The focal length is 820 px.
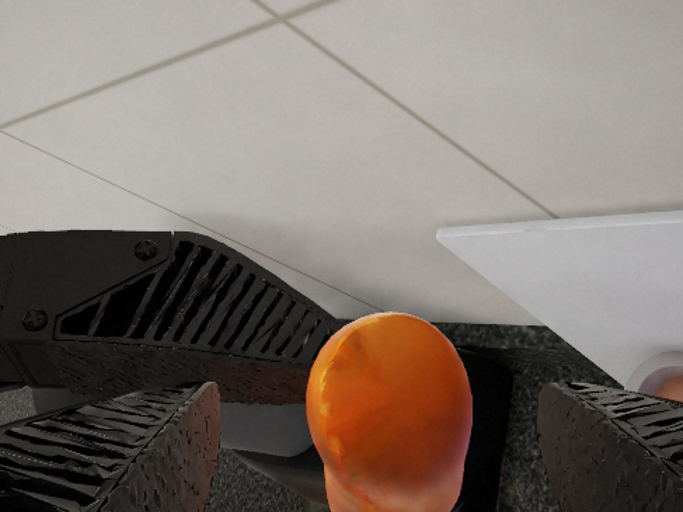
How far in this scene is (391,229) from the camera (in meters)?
0.544

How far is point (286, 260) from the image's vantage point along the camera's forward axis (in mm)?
691

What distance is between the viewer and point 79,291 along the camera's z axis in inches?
6.23

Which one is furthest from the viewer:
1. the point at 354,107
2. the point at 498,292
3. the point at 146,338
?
the point at 498,292

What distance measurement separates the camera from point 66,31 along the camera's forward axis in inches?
15.04

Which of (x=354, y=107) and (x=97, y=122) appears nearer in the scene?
(x=354, y=107)

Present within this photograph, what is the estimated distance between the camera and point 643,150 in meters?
0.356

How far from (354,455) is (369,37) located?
0.244 m

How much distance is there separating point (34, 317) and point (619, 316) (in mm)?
445

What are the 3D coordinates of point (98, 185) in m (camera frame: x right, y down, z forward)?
(-0.181, -0.052, 0.615)

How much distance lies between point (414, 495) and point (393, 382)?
30mm

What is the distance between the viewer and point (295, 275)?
737mm

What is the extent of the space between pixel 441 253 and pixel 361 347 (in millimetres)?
474

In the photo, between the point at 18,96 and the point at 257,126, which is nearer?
the point at 257,126

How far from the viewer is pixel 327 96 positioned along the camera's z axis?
1.247 ft

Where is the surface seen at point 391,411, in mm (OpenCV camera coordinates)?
(6, 20, 106)

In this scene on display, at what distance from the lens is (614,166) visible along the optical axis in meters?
0.377
